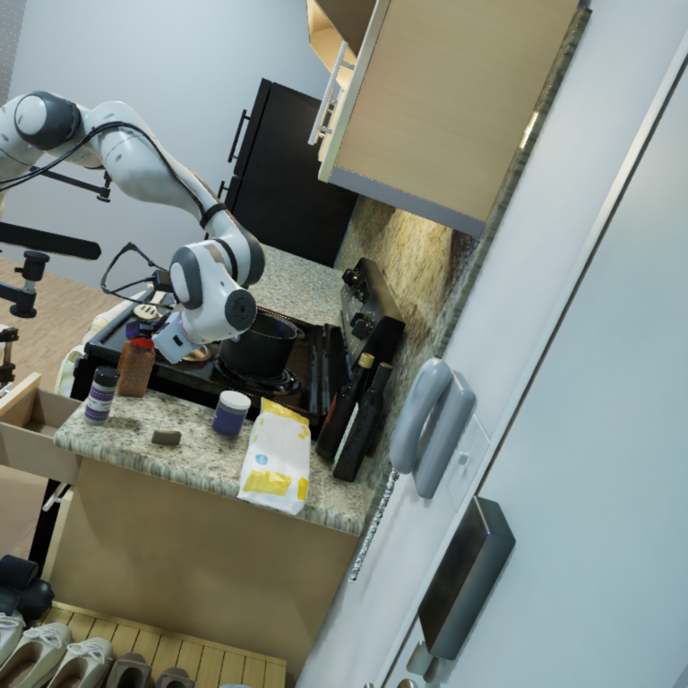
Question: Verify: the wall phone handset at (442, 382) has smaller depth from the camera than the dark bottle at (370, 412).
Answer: yep

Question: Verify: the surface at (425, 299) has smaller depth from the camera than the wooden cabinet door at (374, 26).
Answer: nope

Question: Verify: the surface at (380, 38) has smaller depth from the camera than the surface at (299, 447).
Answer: yep

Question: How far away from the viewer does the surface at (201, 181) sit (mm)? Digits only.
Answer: 1181

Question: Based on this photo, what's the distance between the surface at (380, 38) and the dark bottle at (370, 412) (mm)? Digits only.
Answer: 697

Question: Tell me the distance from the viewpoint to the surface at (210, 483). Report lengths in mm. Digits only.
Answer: 1180

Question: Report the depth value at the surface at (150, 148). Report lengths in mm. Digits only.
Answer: 1122

